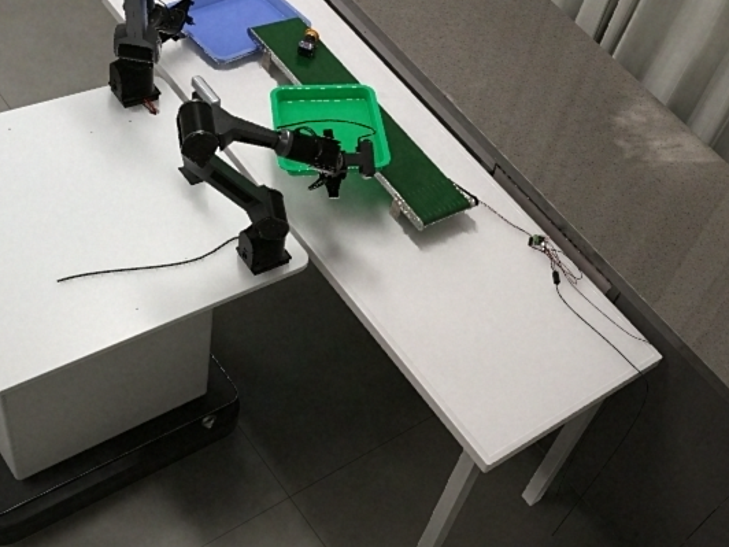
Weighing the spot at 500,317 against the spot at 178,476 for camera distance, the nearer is the spot at 500,317.
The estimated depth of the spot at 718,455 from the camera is 7.0 ft.
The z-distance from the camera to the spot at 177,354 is 7.8 ft.
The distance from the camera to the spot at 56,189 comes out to 7.1 ft.
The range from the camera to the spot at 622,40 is 8.9 ft.
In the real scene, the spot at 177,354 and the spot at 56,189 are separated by 1.5 ft, point to point.
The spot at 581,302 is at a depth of 7.3 ft.
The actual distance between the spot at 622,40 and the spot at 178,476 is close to 5.6 ft.
